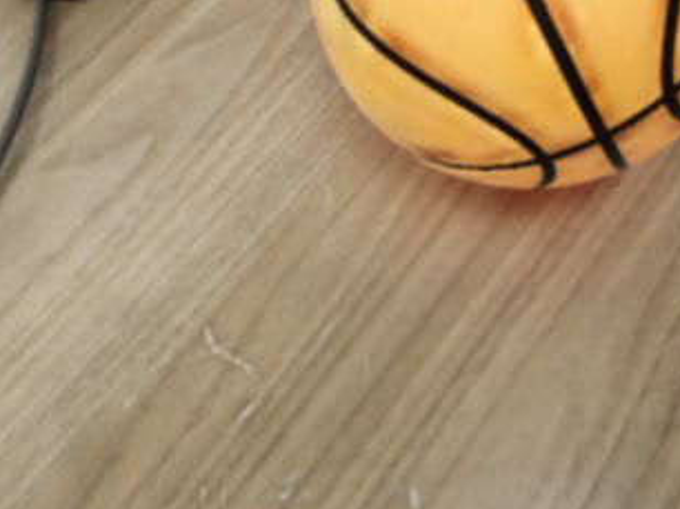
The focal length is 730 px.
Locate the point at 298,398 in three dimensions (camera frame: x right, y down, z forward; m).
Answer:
(-0.012, 0.042, 0.216)

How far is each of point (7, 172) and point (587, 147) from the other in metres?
0.193

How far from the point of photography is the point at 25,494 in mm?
216

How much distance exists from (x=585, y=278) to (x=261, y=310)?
100 mm

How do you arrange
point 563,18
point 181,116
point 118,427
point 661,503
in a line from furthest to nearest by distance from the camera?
point 181,116, point 118,427, point 661,503, point 563,18

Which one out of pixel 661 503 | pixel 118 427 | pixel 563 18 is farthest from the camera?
pixel 118 427

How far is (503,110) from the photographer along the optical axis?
154mm

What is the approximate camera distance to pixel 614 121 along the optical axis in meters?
0.154

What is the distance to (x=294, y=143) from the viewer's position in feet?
0.807

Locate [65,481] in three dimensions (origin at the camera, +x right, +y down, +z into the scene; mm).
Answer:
(-77, 64, 216)

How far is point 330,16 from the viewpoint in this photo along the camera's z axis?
0.565 ft

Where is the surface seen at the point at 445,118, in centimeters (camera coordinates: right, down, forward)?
(2.4, -3.1, 16.3)

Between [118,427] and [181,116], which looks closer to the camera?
[118,427]

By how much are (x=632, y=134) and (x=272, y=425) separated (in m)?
0.127

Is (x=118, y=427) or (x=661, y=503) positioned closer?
(x=661, y=503)

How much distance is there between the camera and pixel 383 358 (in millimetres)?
217

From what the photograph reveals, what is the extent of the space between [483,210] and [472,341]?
0.043m

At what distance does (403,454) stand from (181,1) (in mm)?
182

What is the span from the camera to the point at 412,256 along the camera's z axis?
227mm

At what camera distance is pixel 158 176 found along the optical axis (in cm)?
24.7

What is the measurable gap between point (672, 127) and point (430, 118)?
0.188 feet

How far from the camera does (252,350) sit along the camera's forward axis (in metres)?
0.223
